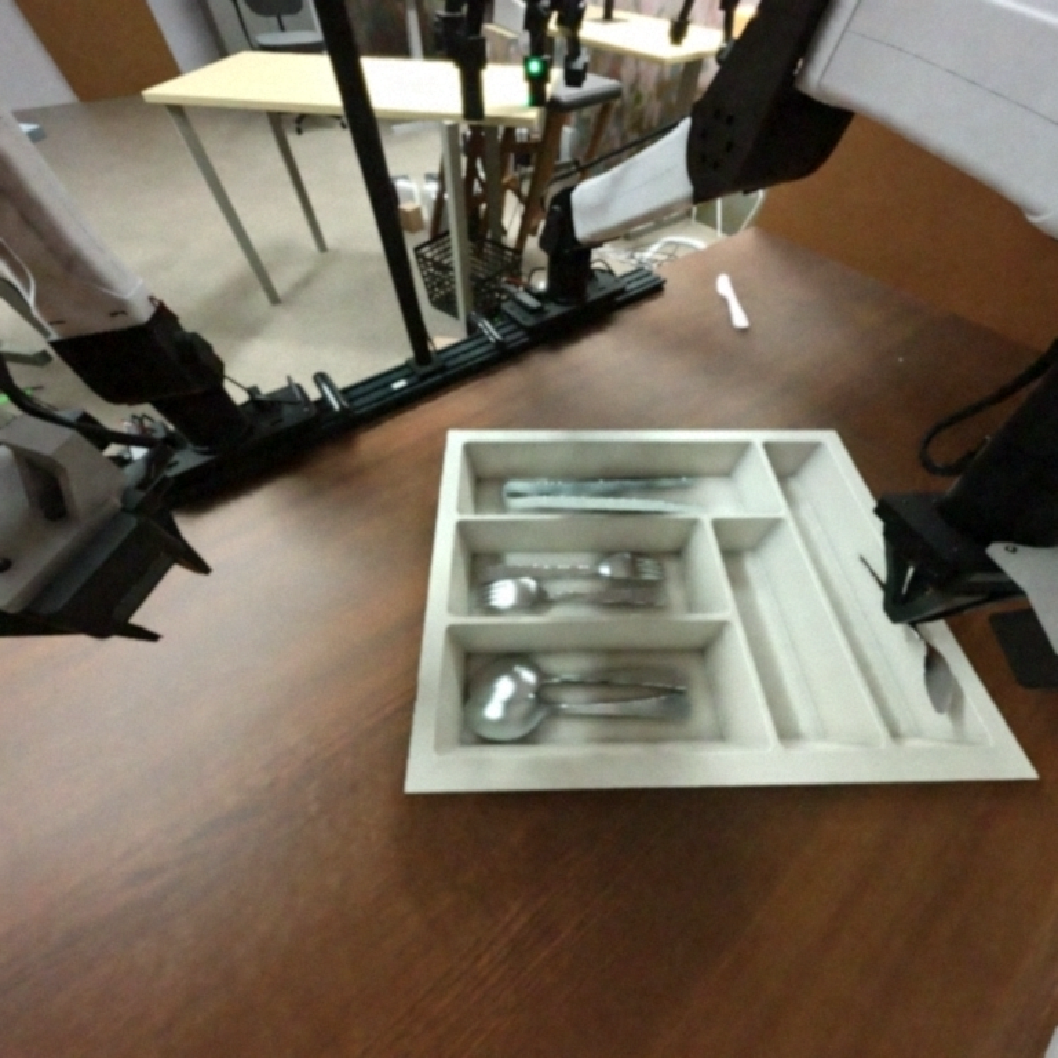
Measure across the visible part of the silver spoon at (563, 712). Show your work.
Physical size ≈ 19.1 cm
Endpoints: (464, 721), (690, 701)
Size in the image = √((690 - 464)² + (721 - 701)²) = 227 px
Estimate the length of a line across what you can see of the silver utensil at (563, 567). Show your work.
Physical size ≈ 18.3 cm
Endpoints: (479, 569), (661, 566)
Size in the image = √((661 - 479)² + (569 - 566)²) = 182 px
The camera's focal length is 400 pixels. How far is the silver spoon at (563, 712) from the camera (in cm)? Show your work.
Distance = focal length · physical size / size in the image = 400 · 19.1 / 227 = 33.7 cm
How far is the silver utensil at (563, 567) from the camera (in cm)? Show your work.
Distance = focal length · physical size / size in the image = 400 · 18.3 / 182 = 40.2 cm
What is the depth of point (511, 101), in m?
1.343
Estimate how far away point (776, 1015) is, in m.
0.249
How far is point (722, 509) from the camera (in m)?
0.451
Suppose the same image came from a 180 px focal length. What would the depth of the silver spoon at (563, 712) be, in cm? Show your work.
Distance = focal length · physical size / size in the image = 180 · 19.1 / 227 = 15.1 cm
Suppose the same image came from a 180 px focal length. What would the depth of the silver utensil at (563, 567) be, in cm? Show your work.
Distance = focal length · physical size / size in the image = 180 · 18.3 / 182 = 18.1 cm
